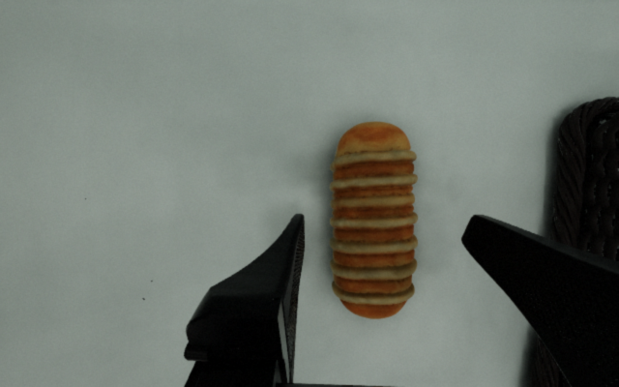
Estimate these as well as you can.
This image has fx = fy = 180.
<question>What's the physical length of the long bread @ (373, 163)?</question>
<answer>5.5 in</answer>
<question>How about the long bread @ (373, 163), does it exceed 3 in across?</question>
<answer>no</answer>
